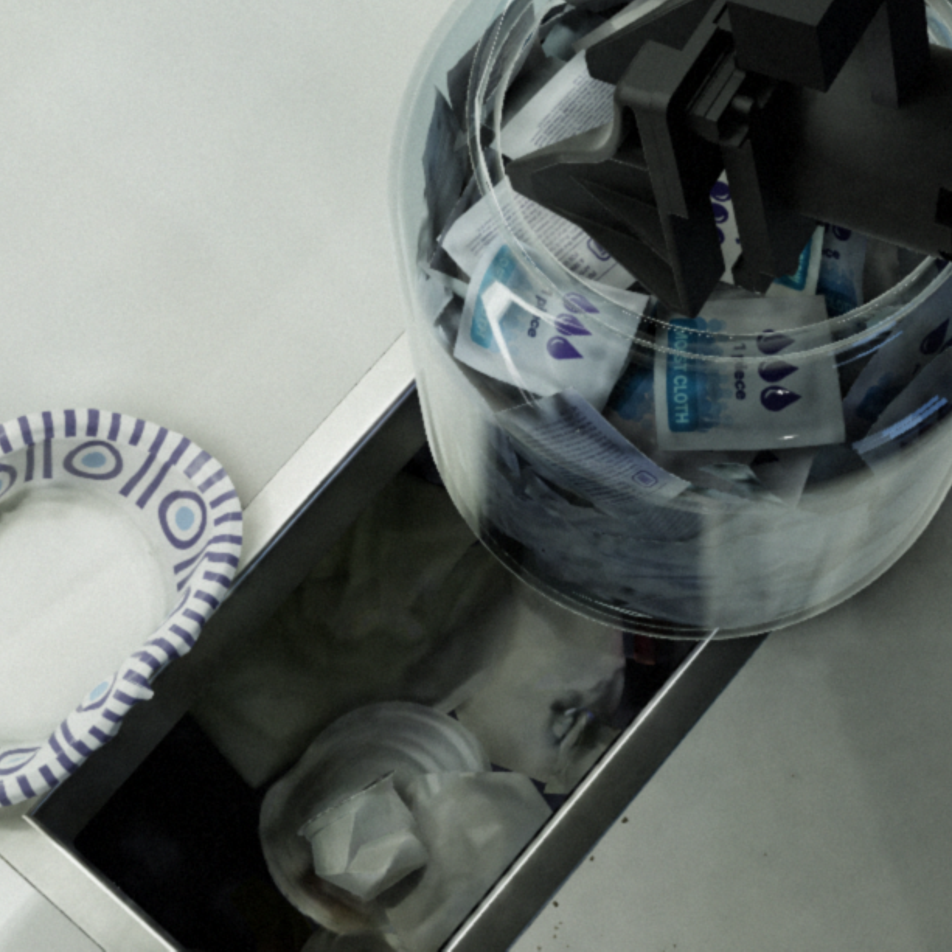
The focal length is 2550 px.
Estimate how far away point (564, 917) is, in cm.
93.8
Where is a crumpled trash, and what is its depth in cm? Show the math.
Pixel: (370, 836)
Edges: (316, 874), (413, 815)
Apparent size = sqrt((413 - 316)^2 + (874 - 815)^2) = 114 px
True size ≈ 5.1 cm
Distance from the camera = focal length * true size / apparent size = 2550 * 5.1 / 114 = 114.1 cm
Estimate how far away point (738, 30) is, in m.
0.641
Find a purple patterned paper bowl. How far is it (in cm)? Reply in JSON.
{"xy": [3, 567], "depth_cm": 98.5}
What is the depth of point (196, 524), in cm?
97.8
